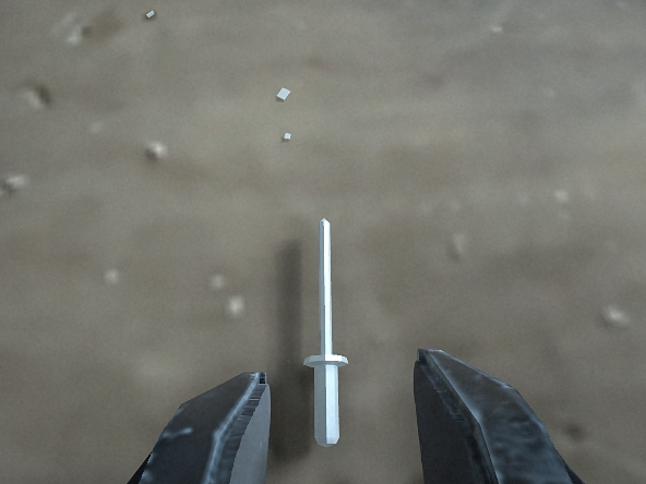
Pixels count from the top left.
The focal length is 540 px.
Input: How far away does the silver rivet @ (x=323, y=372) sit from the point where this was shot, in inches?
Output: 3.5 in
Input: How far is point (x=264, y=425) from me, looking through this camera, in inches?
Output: 2.9 in
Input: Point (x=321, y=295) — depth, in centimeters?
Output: 9.6 cm
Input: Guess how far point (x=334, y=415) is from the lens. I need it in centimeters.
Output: 8.8 cm
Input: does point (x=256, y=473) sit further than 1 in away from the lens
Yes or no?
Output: Yes
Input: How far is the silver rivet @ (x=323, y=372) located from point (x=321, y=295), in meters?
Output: 0.014 m
